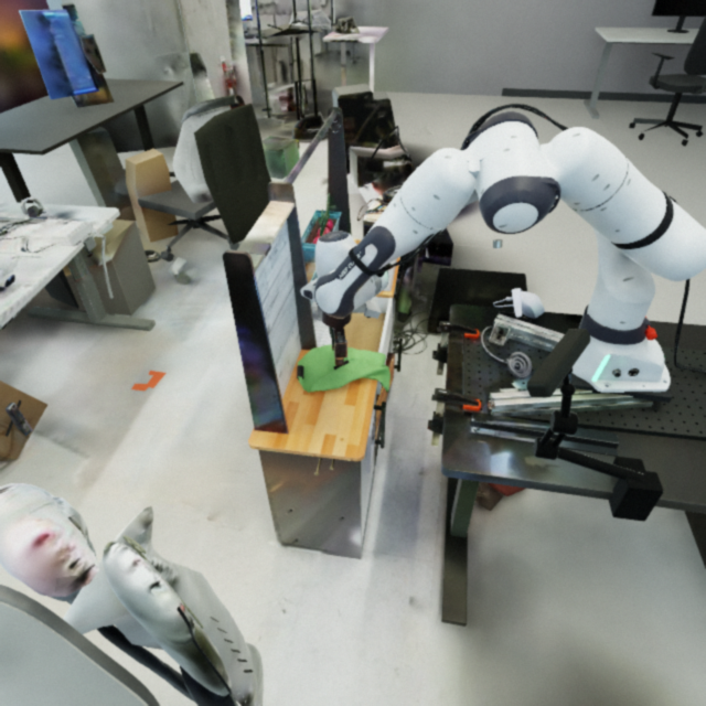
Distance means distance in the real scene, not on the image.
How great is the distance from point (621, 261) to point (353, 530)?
1.02 m

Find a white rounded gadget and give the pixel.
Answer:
(531, 306)

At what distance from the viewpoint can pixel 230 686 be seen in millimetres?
731

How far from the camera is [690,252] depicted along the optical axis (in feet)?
2.79

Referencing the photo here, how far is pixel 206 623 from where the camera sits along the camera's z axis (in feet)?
2.58

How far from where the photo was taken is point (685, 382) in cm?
119.0

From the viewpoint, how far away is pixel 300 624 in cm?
146.8

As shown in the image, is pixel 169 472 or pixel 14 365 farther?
pixel 14 365

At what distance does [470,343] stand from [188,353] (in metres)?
1.56

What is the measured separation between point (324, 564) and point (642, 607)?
956 mm

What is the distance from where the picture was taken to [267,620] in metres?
1.48

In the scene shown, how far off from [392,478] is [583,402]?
90.8 centimetres

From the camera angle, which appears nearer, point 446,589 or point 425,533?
point 446,589

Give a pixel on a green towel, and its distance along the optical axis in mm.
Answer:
[360,365], 1448 mm

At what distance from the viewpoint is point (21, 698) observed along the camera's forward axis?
1.908ft

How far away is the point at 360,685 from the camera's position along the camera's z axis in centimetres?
134.8

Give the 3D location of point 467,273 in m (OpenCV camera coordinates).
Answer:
(0.626, -0.439, 2.770)

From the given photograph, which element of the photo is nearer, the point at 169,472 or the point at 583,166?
the point at 583,166

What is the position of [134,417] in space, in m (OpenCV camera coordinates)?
(-0.914, 0.269, 2.107)
